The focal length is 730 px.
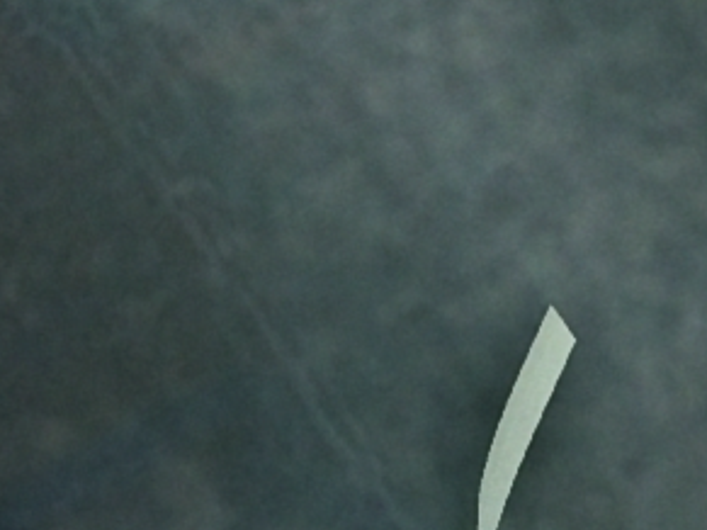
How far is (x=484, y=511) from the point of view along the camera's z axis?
11.8 cm

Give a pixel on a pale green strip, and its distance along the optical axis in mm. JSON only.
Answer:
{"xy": [513, 436], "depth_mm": 113}

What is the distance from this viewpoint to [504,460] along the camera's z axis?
11.4cm

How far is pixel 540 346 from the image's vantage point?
11.7 cm

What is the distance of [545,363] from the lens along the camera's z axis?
112 mm

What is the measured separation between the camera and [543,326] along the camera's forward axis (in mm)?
120

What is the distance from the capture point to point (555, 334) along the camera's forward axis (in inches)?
4.44
